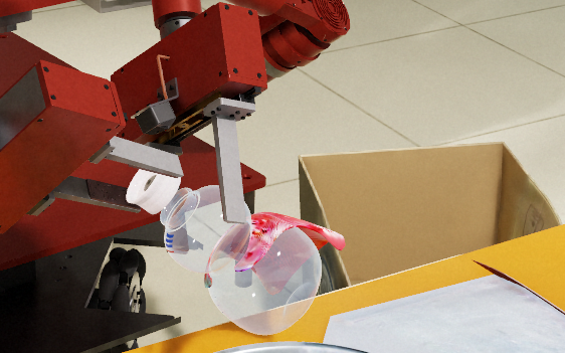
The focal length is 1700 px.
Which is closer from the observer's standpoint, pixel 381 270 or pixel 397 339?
pixel 397 339

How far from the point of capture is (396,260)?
2.242 m

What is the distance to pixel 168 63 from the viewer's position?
1470 mm

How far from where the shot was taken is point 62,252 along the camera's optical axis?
1.996m

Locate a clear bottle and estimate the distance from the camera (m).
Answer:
(203, 236), 1.402 m

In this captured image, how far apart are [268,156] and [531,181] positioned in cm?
61.1

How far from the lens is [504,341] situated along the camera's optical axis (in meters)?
1.530

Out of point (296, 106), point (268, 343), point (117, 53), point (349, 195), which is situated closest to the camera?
point (268, 343)

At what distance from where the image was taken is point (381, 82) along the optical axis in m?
2.894

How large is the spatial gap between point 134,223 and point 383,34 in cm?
140.5

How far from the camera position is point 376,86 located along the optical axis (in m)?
2.876

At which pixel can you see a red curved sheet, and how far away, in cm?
(264, 224), 143.9 cm

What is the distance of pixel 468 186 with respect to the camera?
2.208m

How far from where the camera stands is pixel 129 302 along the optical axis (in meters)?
1.915

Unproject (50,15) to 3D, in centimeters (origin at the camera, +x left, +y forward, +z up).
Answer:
(42.9, 313.5, 29.8)

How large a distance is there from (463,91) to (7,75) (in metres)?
0.992

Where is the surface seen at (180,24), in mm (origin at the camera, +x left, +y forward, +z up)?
(89, 1481, 133)

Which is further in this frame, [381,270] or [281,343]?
[381,270]

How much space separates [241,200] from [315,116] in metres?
1.346
